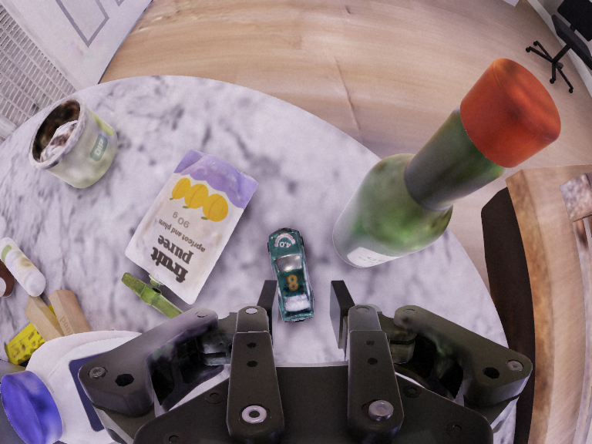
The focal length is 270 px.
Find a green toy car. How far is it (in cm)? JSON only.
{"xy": [284, 250], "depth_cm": 19.5}
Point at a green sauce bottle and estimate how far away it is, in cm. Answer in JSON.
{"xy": [373, 217], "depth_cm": 11.2}
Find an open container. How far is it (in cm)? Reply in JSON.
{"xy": [81, 133], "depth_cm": 17.3}
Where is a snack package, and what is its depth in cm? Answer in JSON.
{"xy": [202, 207], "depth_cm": 18.8}
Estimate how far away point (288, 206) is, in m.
0.22
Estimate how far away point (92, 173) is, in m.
0.21
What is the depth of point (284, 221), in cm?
21.4
